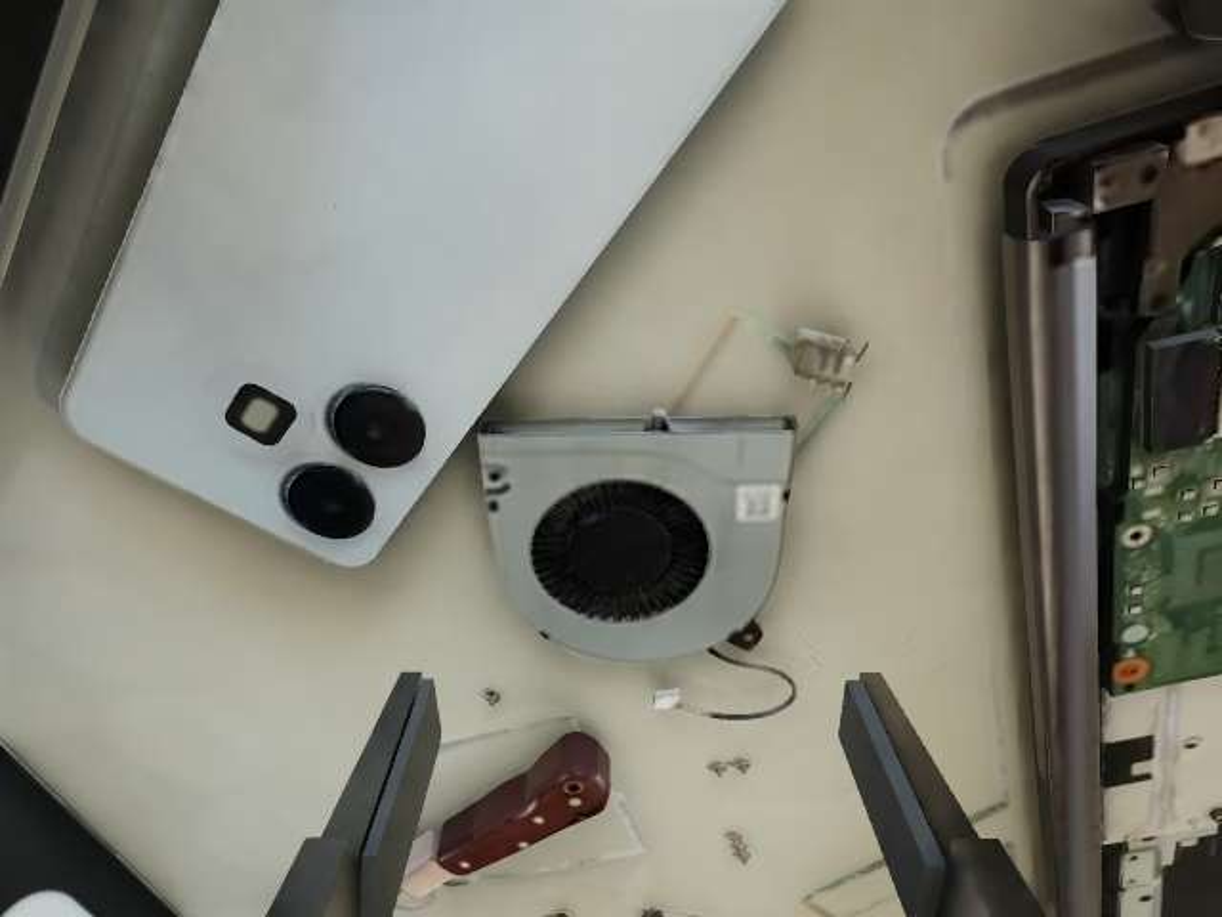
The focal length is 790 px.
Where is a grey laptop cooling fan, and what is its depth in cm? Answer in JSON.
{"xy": [663, 543], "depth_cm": 19.0}
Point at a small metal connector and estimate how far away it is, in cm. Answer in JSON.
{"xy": [823, 352], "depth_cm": 16.2}
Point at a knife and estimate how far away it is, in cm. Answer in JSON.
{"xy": [569, 772], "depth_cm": 22.3}
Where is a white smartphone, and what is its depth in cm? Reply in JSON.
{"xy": [503, 142], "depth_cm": 14.0}
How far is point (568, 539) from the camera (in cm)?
19.0
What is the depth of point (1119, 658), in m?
0.202
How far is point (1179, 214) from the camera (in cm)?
14.0
